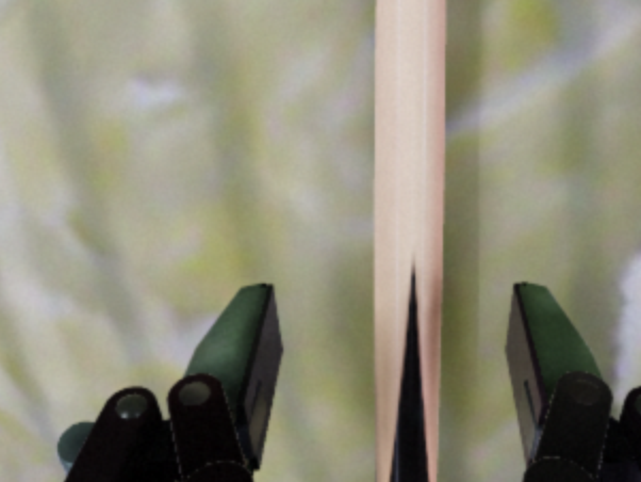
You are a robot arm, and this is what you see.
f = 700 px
Need depth of pixel (409, 451) from the camera. Report lengths in cm.
16.8 centimetres.

What distance is pixel (541, 395) from the camera at, in cm?
11.7 centimetres.

Give me the depth of pixel (395, 436). Report lengths in cm.
16.7 centimetres.

